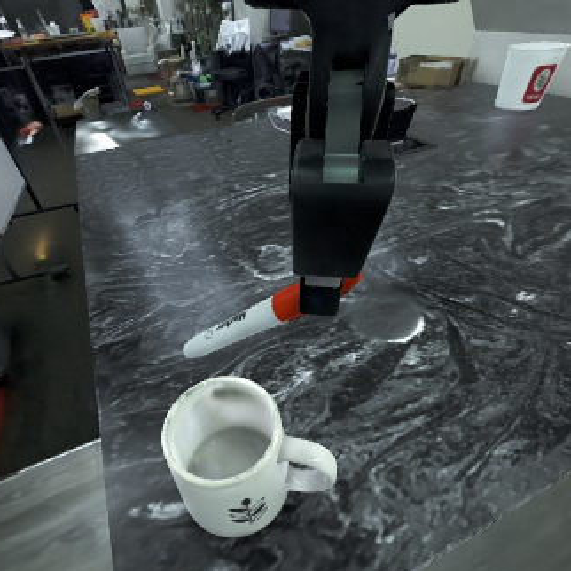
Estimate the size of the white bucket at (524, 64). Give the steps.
True size ≈ 21.4 cm
Opposite edges: (523, 109), (540, 42)
Apparent size = √((540 − 523)² + (109 − 42)²) = 69 px
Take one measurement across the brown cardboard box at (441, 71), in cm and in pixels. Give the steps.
True size ≈ 27.7 cm
Opposite edges: (397, 68), (466, 73)
Apparent size = √((466 − 397)² + (73 − 68)²) = 69 px
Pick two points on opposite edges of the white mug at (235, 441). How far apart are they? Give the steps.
True size ≈ 12.8 cm
Opposite edges: (200, 382), (278, 512)
Apparent size = √((278 − 200)² + (512 − 382)²) = 152 px
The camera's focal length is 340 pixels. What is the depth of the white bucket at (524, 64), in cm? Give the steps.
Distance = focal length × true size / apparent size = 340 × 21.4 / 69 = 105.4 cm
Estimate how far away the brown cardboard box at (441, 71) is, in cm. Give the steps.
Distance = focal length × true size / apparent size = 340 × 27.7 / 69 = 136.5 cm
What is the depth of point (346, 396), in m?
0.38
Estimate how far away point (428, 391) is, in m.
0.38
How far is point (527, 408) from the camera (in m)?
0.36
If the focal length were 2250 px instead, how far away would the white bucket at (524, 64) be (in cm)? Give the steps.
Distance = focal length × true size / apparent size = 2250 × 21.4 / 69 = 697.8 cm
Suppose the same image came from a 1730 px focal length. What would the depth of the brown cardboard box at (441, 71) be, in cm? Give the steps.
Distance = focal length × true size / apparent size = 1730 × 27.7 / 69 = 694.5 cm
